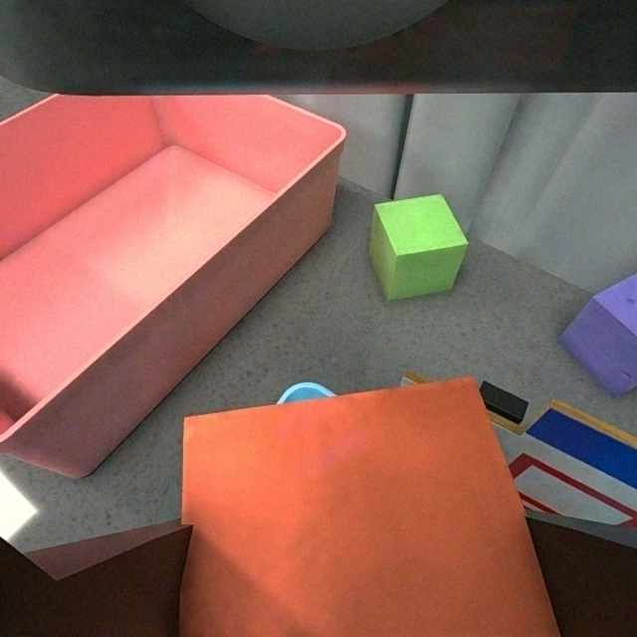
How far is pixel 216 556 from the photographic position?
0.076 m

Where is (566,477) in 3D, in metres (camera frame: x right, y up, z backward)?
(0.080, -0.051, -0.144)

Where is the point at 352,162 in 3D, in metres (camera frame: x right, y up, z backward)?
(0.036, 0.165, -0.473)

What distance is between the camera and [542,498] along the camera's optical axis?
0.531 ft

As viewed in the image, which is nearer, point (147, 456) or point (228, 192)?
point (147, 456)

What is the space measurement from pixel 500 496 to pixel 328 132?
353mm

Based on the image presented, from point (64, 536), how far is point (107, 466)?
49mm

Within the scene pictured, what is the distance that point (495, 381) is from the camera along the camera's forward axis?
353mm

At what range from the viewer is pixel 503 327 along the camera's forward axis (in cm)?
38.2

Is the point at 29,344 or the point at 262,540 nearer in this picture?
the point at 262,540

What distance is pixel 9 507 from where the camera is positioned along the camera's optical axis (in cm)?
30.2

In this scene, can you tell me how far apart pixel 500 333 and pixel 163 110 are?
0.417m

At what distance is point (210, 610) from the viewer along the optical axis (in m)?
0.071

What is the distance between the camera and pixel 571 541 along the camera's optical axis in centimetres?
6.6

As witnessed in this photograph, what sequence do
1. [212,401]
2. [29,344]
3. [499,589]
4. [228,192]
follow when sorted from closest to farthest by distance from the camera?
1. [499,589]
2. [212,401]
3. [29,344]
4. [228,192]

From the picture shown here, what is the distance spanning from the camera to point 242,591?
0.239 ft

